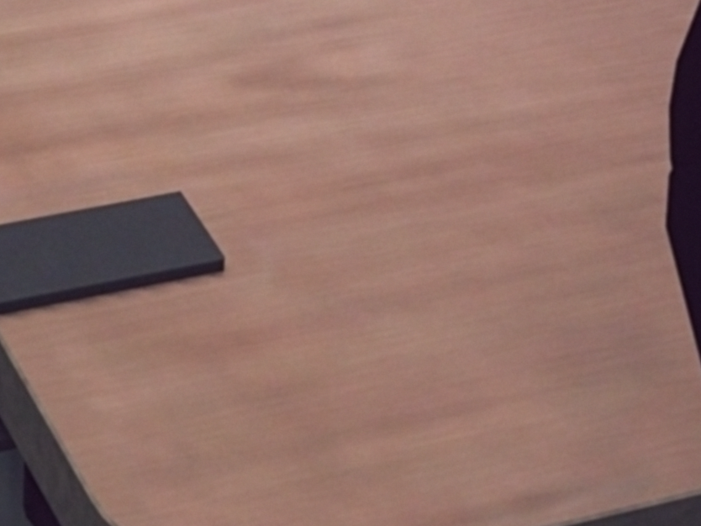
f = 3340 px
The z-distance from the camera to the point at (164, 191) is 57.7 cm.
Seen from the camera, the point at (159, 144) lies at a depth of 58.9 cm.
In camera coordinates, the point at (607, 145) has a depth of 59.9 cm.
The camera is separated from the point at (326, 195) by 58.0 cm.
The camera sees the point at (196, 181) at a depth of 58.0 cm.
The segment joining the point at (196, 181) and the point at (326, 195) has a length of 2.3 cm.
